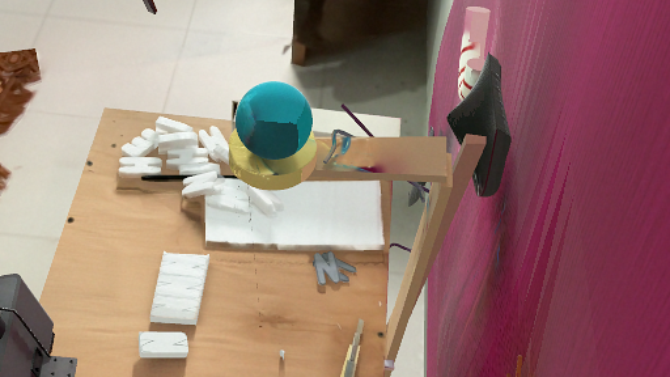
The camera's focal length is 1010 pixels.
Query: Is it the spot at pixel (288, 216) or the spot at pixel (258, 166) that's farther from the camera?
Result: Of the spot at pixel (288, 216) and the spot at pixel (258, 166), the one with the larger depth is the spot at pixel (288, 216).
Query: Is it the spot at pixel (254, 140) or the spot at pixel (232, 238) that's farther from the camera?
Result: Of the spot at pixel (254, 140) and the spot at pixel (232, 238), the one with the larger depth is the spot at pixel (232, 238).
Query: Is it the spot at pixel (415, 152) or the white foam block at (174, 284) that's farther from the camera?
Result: Of the spot at pixel (415, 152) and the white foam block at (174, 284), the one with the larger depth is the white foam block at (174, 284).
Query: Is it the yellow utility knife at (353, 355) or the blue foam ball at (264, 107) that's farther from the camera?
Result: Of the yellow utility knife at (353, 355) and the blue foam ball at (264, 107), the one with the larger depth is the yellow utility knife.
